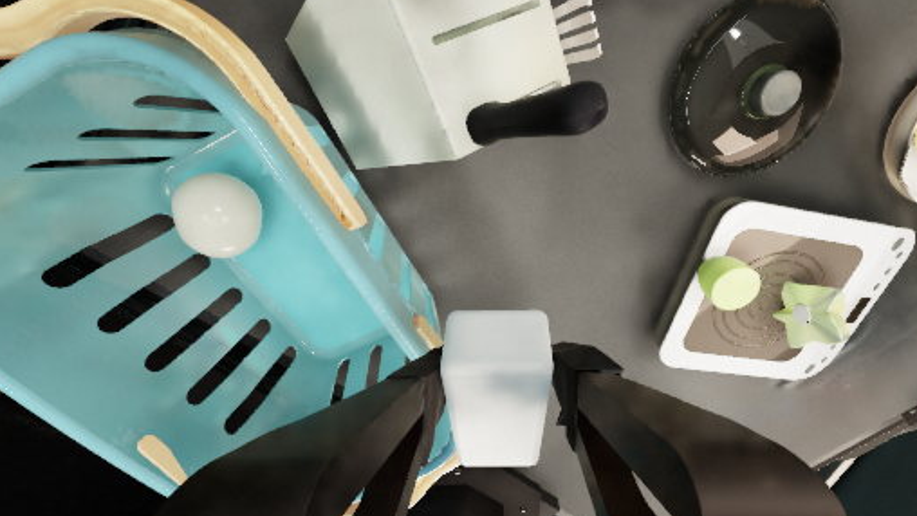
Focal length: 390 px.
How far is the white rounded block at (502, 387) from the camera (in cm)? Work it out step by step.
True span ≈ 2.9 cm
Endpoints: (444, 387), (550, 387)
Span in pixels = 550 - 444 = 106 px
Distance from the camera = focal length × true span / span in pixels = 390 × 2.9 / 106 = 10.7 cm
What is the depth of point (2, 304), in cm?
18.4
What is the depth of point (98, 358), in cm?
21.0
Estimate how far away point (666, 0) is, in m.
0.24
